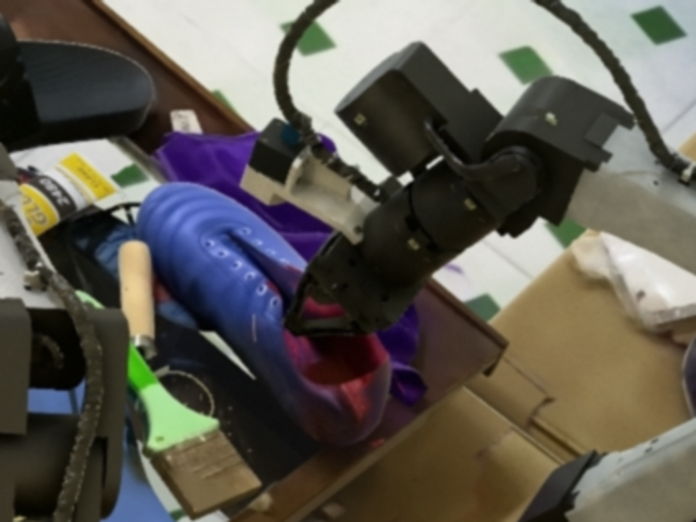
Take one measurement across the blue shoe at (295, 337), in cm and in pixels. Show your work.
Actual span ≈ 24.2 cm
Edges: (152, 189), (378, 423)
Apparent span = sqrt((378 - 152)^2 + (423 - 189)^2) = 325 px
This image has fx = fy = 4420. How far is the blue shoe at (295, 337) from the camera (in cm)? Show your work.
Distance from the camera = focal length * actual span / apparent span = 4420 * 24.2 / 325 = 329.1 cm
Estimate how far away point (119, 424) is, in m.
2.587
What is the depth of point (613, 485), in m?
2.882
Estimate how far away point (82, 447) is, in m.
2.562
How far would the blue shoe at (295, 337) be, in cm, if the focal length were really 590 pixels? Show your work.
Distance from the camera = focal length * actual span / apparent span = 590 * 24.2 / 325 = 43.9 cm
